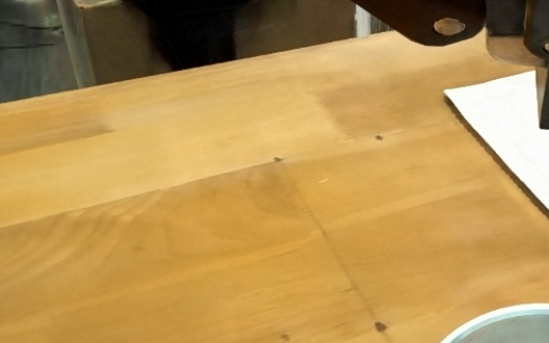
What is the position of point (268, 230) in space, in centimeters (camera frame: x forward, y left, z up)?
(43.7, 0.2, -3.0)

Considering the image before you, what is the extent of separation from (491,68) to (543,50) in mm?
468

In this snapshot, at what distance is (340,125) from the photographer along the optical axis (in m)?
0.521

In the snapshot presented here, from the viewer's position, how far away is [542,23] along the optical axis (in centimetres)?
11.5

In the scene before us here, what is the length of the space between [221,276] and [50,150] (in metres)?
0.173

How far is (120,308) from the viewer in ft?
1.310

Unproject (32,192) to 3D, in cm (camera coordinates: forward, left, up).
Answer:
(48.8, 13.3, -1.0)

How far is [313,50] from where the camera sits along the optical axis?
62.0 centimetres

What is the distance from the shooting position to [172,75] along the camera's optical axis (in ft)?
1.972

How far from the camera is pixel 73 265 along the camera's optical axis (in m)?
0.429

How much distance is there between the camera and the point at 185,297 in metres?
0.400

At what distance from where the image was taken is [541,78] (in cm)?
15.3

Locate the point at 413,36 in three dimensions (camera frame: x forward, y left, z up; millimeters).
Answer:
(124, -22, 21)

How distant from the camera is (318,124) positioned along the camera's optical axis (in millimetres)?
525
